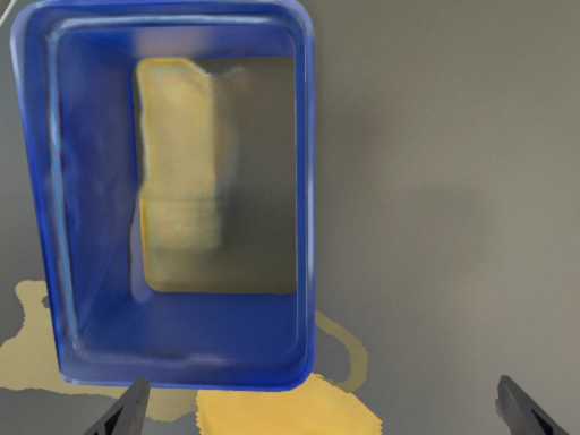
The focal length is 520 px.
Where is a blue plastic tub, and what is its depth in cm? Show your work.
Location: (66, 104)
Edge pixels: (33, 195), (314, 195)
Size in pixels = 314 - 33 = 281 px
Physical size ≈ 10.6 cm
Depth = focal length × physical size / size in pixels = 520 × 10.6 / 281 = 19.6 cm
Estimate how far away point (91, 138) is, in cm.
22.6
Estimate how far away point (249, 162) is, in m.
0.267
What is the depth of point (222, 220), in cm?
27.4
